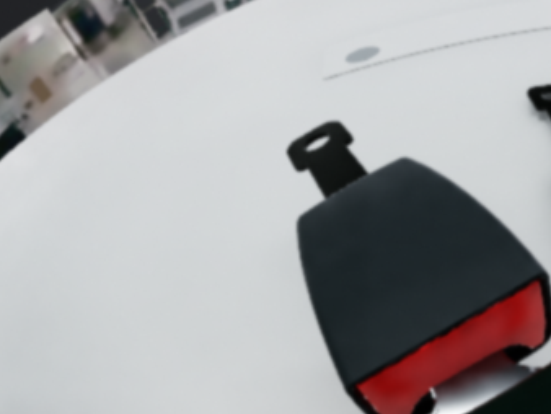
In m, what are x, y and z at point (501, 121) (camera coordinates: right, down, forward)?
(0.145, -0.062, 0.242)

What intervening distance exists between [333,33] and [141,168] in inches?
11.16

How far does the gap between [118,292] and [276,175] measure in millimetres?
151

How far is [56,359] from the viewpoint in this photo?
290mm

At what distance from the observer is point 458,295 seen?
73mm

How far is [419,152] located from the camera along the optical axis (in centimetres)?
25.4

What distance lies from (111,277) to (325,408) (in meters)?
0.228

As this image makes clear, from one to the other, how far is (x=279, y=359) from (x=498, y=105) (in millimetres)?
221

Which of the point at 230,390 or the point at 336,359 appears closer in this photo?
the point at 336,359

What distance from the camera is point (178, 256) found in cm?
29.6

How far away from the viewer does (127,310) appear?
0.282 m

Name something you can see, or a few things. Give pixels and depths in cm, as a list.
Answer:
- black seat belt buckle (427, 251): 8.5 cm

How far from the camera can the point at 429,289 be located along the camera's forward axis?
0.078 meters

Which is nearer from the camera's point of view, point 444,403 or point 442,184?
point 444,403

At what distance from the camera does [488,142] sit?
23.3 cm

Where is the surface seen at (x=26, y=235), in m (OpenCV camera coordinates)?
(-0.366, 0.026, 0.537)

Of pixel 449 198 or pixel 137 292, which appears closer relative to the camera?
pixel 449 198

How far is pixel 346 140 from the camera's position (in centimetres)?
18.6
